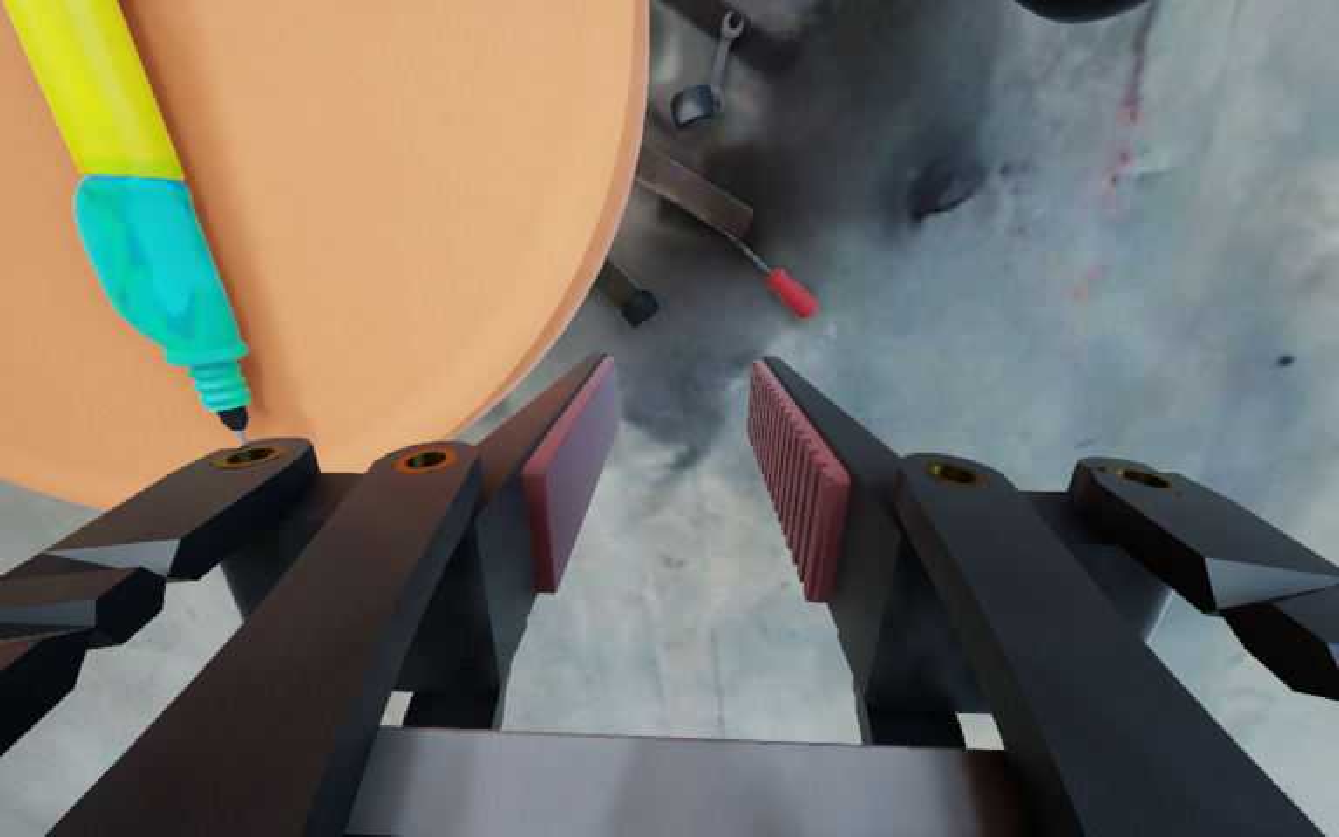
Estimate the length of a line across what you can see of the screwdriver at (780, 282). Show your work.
True size ≈ 13.0 cm
Edges: (736, 239), (812, 314)
Size in pixels = sqrt((812 - 736)^2 + (314 - 239)^2) = 107 px
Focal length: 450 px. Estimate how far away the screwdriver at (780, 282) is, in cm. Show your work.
Depth = focal length * true size / size in pixels = 450 * 13.0 / 107 = 54.7 cm
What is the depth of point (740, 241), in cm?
53.8
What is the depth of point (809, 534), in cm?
6.7
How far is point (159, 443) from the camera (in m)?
0.143
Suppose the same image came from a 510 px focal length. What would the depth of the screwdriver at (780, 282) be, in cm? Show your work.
Depth = focal length * true size / size in pixels = 510 * 13.0 / 107 = 62.0 cm
